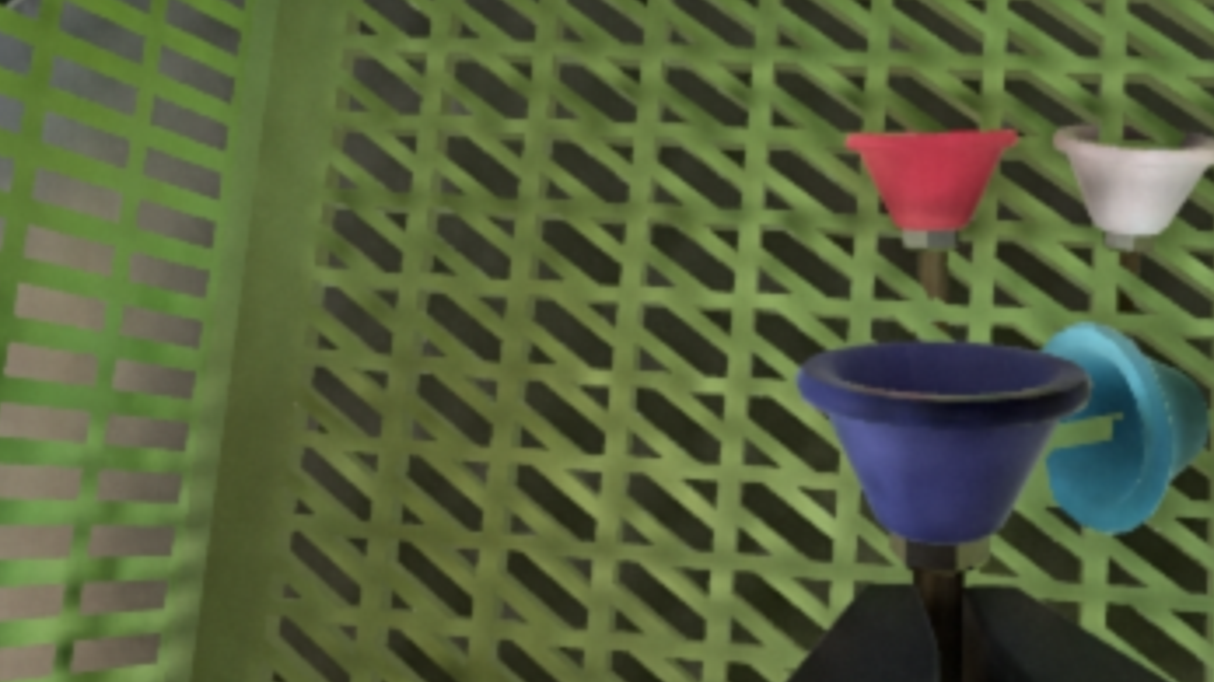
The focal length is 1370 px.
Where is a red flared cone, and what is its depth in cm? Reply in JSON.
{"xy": [932, 187], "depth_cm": 17.9}
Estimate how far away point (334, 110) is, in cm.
20.3
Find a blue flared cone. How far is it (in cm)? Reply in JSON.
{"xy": [967, 463], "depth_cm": 9.4}
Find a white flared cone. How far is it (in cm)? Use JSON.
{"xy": [1135, 211], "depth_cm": 17.7}
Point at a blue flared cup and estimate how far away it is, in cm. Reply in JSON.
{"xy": [1156, 438], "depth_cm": 16.0}
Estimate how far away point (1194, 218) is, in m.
0.196
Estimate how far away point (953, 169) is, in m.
0.178
